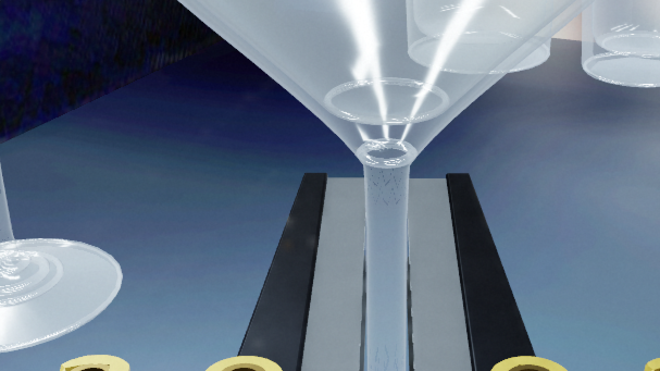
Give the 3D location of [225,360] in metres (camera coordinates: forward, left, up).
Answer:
(0.132, 0.013, -0.022)

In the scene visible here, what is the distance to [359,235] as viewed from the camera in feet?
0.580

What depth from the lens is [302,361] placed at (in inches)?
5.57

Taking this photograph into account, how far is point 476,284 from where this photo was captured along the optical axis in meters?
0.158

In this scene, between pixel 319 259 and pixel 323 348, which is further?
pixel 319 259

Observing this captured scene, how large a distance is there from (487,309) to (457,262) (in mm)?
17

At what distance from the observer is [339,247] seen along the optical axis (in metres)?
0.173

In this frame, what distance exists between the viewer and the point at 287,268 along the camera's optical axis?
0.165 metres

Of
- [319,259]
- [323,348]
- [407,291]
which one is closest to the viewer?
[323,348]

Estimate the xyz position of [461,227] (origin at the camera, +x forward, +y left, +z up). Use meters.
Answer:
(0.177, -0.022, -0.007)

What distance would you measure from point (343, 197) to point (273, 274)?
33mm

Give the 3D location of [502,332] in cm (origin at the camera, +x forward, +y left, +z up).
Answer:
(14.5, -2.4, -2.0)

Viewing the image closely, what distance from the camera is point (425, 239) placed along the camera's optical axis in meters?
0.175

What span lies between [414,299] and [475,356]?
0.019 m

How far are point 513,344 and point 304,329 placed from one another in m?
0.029

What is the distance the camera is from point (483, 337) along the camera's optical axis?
0.144 meters

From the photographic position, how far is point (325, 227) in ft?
0.590

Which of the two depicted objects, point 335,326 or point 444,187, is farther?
point 444,187

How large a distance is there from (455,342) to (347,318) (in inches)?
0.64

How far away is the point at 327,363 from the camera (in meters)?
0.141

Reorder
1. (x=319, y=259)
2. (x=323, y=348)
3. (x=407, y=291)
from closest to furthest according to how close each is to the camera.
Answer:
1. (x=323, y=348)
2. (x=319, y=259)
3. (x=407, y=291)

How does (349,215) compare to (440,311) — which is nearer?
(440,311)
